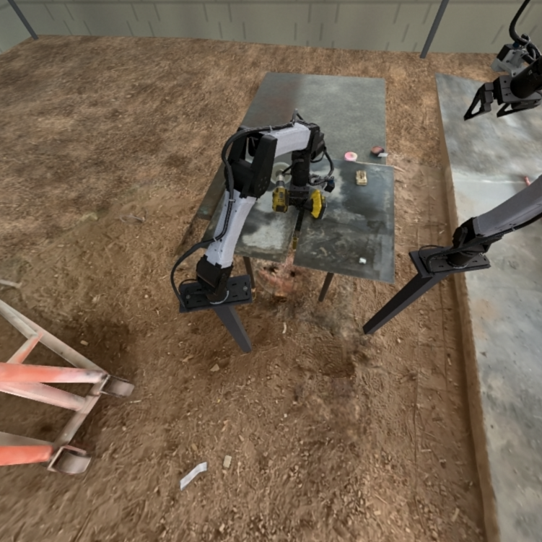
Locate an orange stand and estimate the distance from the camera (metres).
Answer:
[25, 451], 0.978 metres

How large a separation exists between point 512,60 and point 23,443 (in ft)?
7.397

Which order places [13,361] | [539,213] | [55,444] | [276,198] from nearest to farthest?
[539,213] < [276,198] < [13,361] < [55,444]

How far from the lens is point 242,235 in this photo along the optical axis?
86.4cm

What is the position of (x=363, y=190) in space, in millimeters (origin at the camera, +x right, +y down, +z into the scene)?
(371, -327, 953)

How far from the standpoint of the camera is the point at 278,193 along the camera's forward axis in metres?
0.849

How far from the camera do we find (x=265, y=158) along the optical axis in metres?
0.496

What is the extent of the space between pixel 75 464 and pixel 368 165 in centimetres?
185.4

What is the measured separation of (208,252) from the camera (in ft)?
2.006

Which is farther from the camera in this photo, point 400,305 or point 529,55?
point 400,305

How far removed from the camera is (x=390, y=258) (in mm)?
795

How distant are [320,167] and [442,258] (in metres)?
0.595

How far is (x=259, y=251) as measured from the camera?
82.7 centimetres

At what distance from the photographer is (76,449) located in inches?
44.81

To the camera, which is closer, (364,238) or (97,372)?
(364,238)

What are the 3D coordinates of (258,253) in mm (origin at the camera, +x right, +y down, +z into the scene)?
(-44, -63, 823)

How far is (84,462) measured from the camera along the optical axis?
1096 millimetres

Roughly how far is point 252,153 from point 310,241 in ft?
1.252
